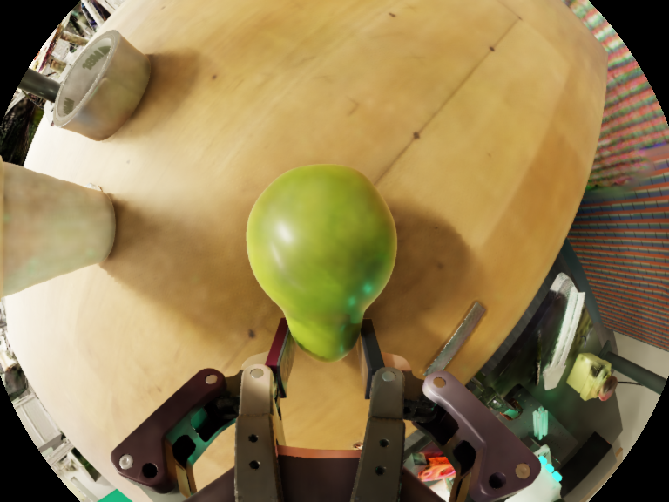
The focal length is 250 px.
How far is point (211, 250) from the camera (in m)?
0.139
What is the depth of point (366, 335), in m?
0.111
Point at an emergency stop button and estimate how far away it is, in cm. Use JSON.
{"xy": [584, 369], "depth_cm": 21.2}
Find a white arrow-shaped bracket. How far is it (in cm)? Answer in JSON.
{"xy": [554, 366], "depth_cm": 23.7}
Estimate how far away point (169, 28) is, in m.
0.126
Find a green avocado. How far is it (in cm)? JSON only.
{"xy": [300, 254], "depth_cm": 7.5}
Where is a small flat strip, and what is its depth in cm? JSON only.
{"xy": [442, 363], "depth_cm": 13.9}
